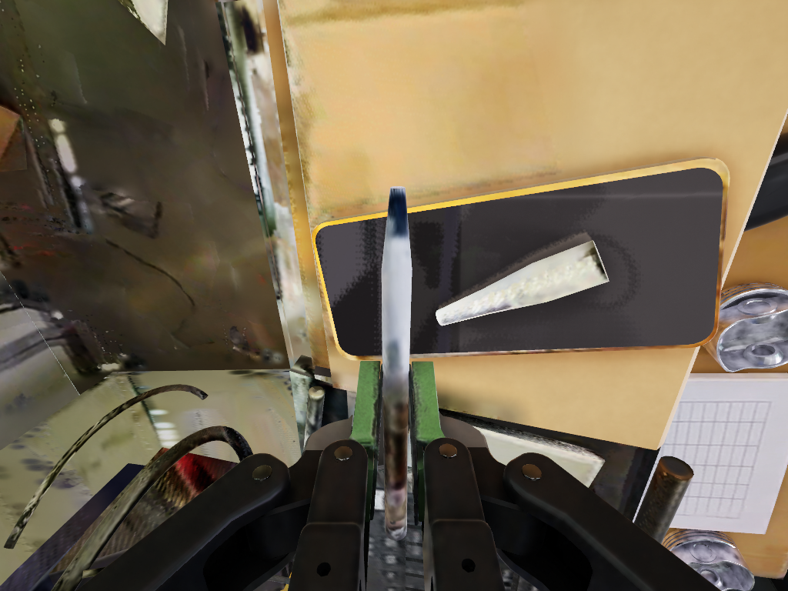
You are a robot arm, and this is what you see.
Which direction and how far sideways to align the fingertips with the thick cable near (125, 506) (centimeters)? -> left 19.3 cm
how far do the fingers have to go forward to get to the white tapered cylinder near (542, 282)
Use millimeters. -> 36 mm
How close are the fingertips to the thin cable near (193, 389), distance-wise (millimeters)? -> 320 mm
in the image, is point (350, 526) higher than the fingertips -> no
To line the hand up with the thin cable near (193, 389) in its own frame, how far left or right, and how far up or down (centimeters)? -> left 19.6 cm, down 15.4 cm
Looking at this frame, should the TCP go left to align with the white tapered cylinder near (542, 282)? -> no
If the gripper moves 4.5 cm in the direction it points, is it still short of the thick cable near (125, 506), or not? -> yes
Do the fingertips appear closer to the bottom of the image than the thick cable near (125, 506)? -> no
